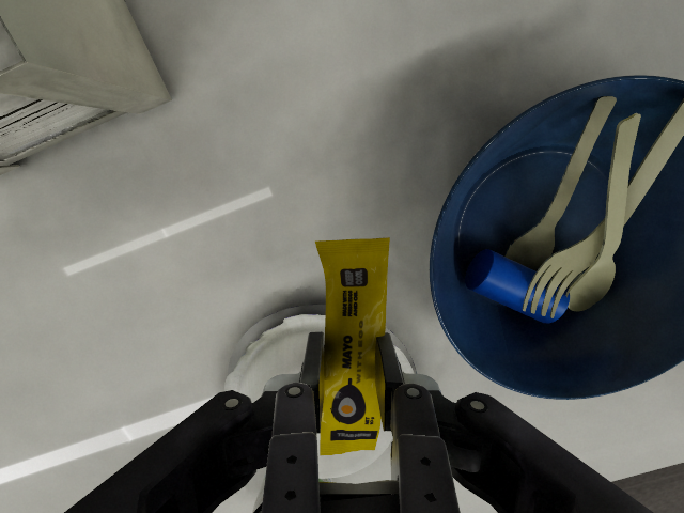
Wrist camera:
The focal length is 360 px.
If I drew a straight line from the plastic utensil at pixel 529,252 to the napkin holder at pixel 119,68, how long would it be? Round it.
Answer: 27 centimetres
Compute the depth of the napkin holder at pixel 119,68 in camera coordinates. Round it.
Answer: 18 centimetres
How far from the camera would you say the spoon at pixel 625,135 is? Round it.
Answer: 15 centimetres
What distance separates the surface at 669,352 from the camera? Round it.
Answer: 21 centimetres
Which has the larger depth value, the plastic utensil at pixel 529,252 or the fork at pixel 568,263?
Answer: The plastic utensil
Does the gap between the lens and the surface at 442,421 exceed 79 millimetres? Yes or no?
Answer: Yes
